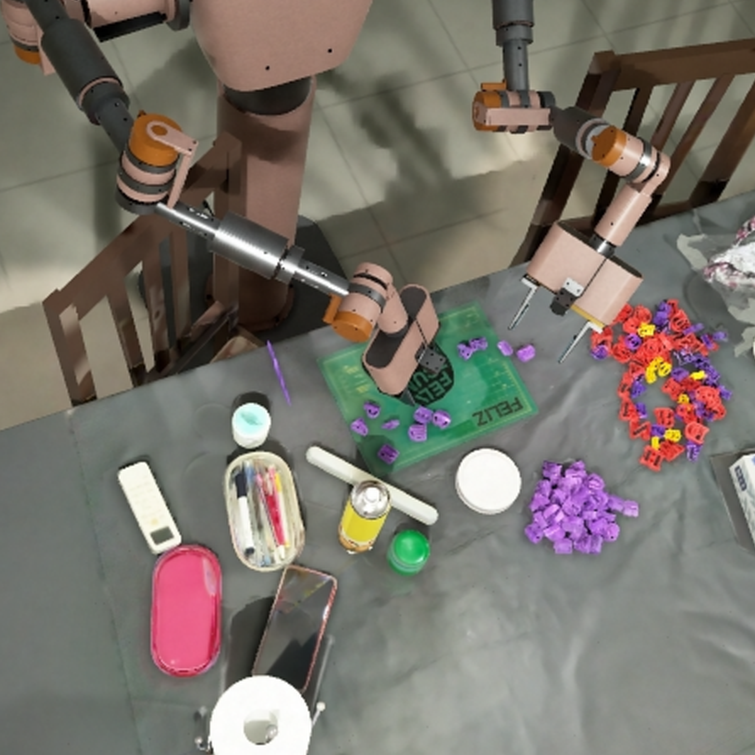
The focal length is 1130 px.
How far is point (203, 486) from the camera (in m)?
1.705
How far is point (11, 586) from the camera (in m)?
1.599
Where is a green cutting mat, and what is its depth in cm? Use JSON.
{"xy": [468, 398], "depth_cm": 183.2}
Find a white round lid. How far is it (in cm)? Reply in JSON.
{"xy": [483, 483], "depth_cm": 175.1}
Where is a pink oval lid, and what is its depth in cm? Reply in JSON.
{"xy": [188, 639], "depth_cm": 159.7}
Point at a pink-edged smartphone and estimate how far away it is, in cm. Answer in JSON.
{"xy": [281, 650], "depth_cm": 159.9}
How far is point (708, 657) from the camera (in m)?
1.693
